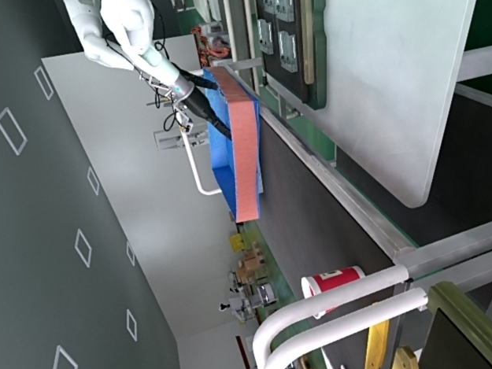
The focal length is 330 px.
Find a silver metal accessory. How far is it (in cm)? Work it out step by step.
Location: (268, 48)
Endpoints: (264, 19), (266, 53)
Apparent size = √((266 − 264)² + (53 − 19)²) = 34 px
Real size ≈ 13.8 cm
Depth = focal length × real size ÷ apparent size = 330 × 13.8 ÷ 34 = 133.9 cm
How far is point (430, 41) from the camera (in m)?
0.649
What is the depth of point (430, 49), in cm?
65.3
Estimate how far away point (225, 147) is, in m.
1.659
